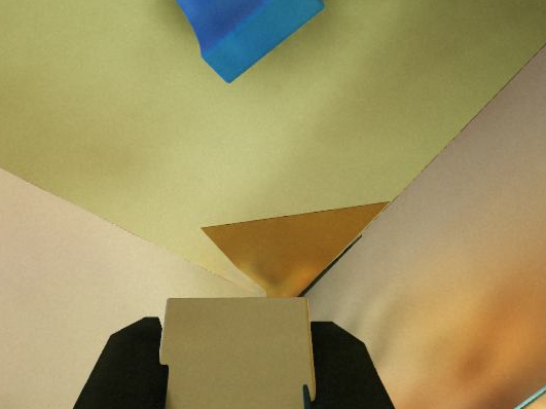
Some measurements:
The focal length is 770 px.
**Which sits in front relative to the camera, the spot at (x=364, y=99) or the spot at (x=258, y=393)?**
spot at (x=258, y=393)

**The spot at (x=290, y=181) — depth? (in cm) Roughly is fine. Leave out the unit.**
24

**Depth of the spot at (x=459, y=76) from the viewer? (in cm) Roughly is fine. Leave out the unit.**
22

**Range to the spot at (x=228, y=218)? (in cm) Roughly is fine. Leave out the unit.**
24

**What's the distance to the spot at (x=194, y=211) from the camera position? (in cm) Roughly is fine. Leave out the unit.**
24

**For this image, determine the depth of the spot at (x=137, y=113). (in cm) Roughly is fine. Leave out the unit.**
22

